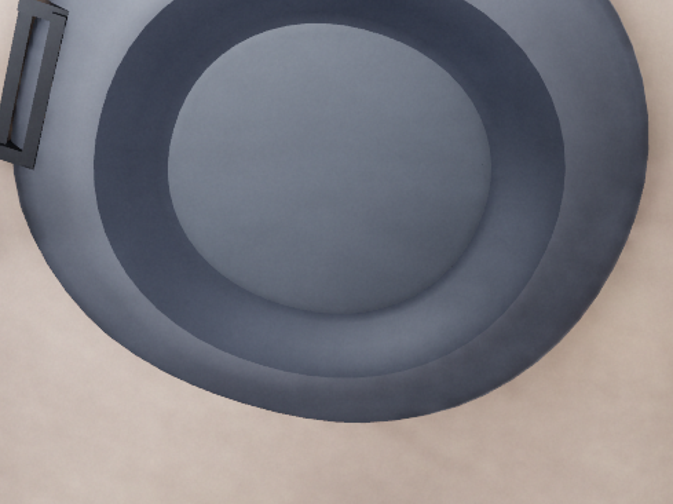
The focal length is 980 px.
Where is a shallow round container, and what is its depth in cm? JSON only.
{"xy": [285, 170], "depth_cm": 10.3}
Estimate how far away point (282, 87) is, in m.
0.099
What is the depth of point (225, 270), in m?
0.109
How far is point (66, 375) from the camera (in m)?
0.115
